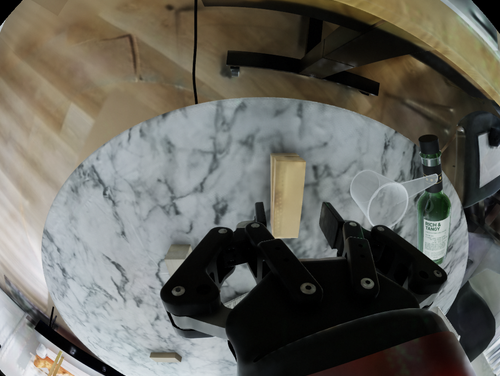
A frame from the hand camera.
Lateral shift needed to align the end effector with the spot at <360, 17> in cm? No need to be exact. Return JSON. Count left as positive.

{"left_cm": -12}

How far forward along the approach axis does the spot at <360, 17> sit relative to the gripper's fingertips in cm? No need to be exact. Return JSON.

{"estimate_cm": 13}

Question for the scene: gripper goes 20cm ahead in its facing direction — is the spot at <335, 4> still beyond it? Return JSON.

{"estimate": false}

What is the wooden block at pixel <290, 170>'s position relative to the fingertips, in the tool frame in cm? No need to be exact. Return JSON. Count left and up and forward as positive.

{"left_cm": 0, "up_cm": 3, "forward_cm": 2}

